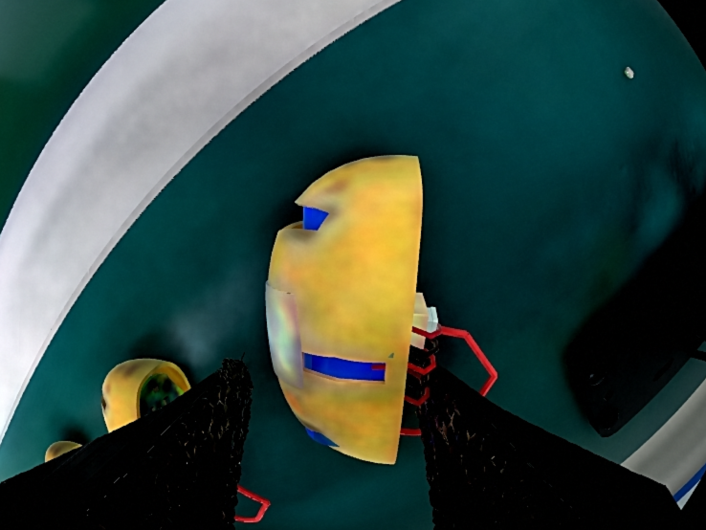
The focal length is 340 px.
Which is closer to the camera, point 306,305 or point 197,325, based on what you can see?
point 306,305

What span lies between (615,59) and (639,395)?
0.146 metres

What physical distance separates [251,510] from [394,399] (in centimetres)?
11.9

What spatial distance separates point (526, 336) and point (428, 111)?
83 mm

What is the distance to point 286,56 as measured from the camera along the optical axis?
78mm

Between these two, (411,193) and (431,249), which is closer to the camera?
(411,193)

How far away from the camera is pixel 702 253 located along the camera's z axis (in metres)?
0.089

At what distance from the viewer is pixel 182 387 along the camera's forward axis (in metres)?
0.103

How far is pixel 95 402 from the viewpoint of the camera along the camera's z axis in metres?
0.111

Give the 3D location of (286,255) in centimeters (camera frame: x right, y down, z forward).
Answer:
(-1.5, -0.2, 7.5)

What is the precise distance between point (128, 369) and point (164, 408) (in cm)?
4.0

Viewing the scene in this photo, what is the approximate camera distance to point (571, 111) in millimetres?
87

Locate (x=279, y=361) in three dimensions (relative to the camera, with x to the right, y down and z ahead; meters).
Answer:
(-0.019, 0.025, 0.084)

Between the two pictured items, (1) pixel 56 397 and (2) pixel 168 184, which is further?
(1) pixel 56 397

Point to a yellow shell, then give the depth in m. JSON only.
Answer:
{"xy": [365, 335], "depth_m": 0.074}

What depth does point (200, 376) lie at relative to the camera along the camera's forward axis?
108 millimetres

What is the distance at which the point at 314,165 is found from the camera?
90 millimetres

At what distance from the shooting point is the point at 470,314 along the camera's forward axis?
4.13 inches
